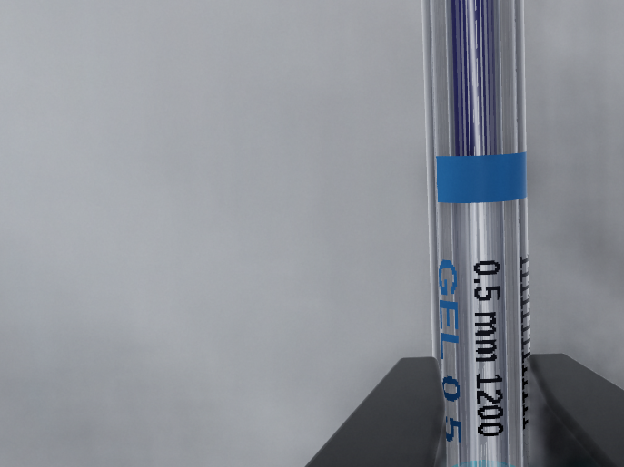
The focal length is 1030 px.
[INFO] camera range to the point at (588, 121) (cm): 13.6
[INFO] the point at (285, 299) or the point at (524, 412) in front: point at (524, 412)
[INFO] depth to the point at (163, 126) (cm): 14.0
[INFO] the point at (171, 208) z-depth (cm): 14.1
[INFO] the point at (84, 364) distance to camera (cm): 14.5
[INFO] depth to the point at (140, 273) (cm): 14.3
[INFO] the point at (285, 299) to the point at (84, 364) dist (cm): 3.0
